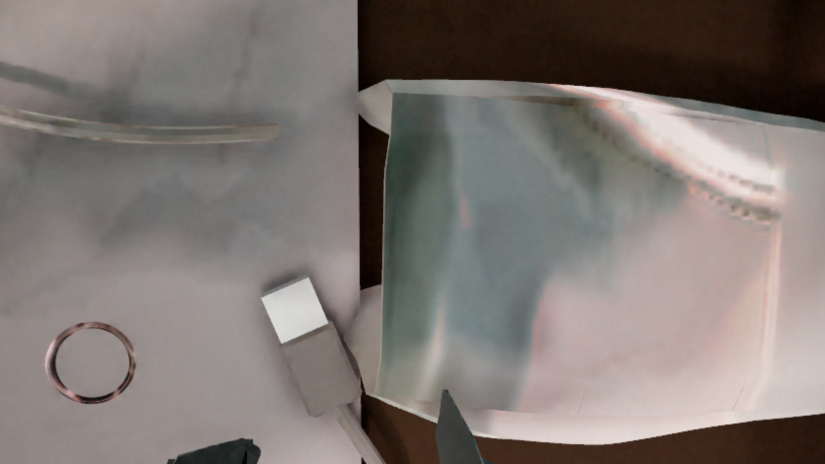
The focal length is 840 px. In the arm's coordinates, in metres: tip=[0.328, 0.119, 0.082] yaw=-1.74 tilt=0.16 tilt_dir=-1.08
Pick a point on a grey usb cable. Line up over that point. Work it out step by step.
Grey usb cable: pixel (302, 344)
Where the gripper would land: (305, 317)
Offset right in the image: about 0.000 m
Offset up in the image: about -0.006 m
Image right, in the arm's axes = (cos(yaw), sin(yaw)) = (cos(-1.74), sin(-1.74)) = (-0.168, -0.986)
Image up, in the arm's axes = (-sin(yaw), cos(yaw)) = (0.986, -0.168)
Move = offset right * image right + offset up * image up = 0.000 * (-0.168, -0.986) + (-0.006) * (0.986, -0.168) = (-0.006, 0.001) m
Target = tip + move = (0.328, 0.119) + (-0.006, 0.001) = (0.322, 0.120) m
Distance to move = sqrt((-0.006)^2 + 0.001^2) = 0.006 m
Lined up already (within 0.02 m)? 0.006 < 0.02, so yes
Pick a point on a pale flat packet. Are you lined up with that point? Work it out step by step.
Pale flat packet: pixel (587, 253)
Where the gripper would land: (305, 317)
Offset right in the image: about 0.050 m
Offset up in the image: about 0.022 m
Image right, in the arm's axes = (cos(yaw), sin(yaw)) = (cos(-1.74), sin(-1.74)) = (-0.168, -0.986)
Image up, in the arm's axes = (-sin(yaw), cos(yaw)) = (0.986, -0.168)
Move = offset right * image right + offset up * image up = 0.050 * (-0.168, -0.986) + 0.022 * (0.986, -0.168) = (0.013, -0.053) m
Target = tip + move = (0.328, 0.119) + (0.013, -0.053) = (0.341, 0.066) m
Distance to move = sqrt(0.013^2 + (-0.053)^2) = 0.055 m
Lined up (within 0.02 m)? 0.055 >= 0.02, so no
